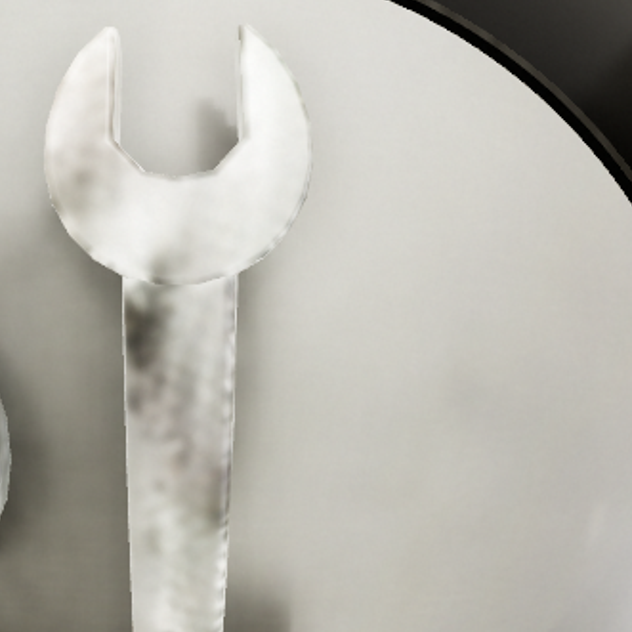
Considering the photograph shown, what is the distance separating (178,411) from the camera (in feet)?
0.212

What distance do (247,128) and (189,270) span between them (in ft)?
0.060

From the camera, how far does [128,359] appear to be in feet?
0.206

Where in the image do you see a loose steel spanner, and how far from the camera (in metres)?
(254, 207), 0.064 metres

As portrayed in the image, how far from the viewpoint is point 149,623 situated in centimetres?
6.7

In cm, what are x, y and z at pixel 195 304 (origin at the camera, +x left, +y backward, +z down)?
(1.4, -6.4, -0.1)

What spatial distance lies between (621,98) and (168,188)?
0.053 meters

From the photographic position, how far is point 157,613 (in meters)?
0.067

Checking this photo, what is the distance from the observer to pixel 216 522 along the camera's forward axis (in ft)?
0.221

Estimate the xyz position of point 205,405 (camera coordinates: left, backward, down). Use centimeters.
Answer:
(1.3, -6.5, 1.1)

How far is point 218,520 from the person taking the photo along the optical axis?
0.067 m

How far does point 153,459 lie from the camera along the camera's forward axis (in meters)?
0.064

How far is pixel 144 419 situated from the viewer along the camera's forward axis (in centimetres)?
6.4
